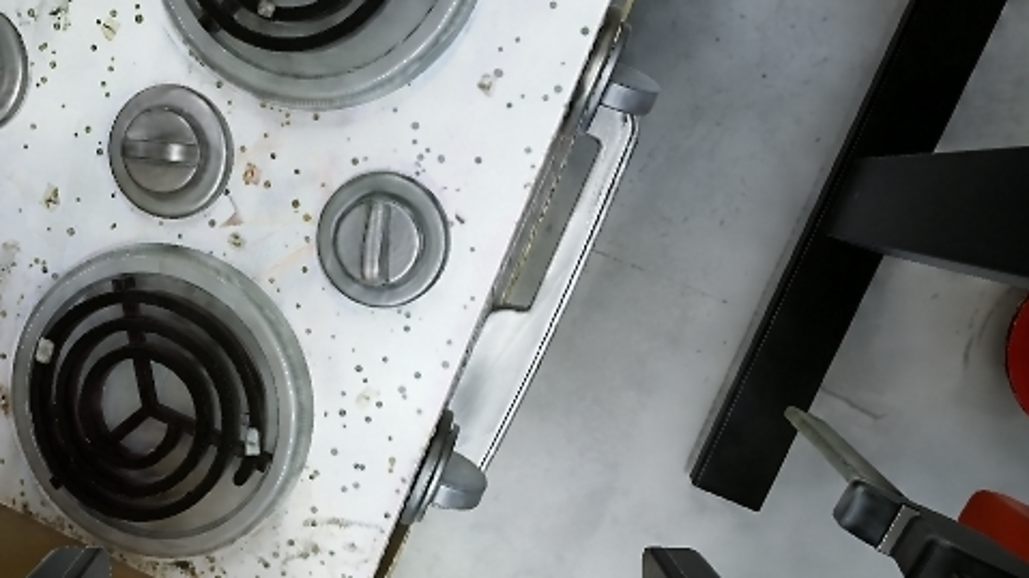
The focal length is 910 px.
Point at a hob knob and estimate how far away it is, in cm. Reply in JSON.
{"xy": [383, 233], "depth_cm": 34.0}
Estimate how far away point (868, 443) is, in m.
0.875
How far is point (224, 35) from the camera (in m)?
0.356
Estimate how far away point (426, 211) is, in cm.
35.0
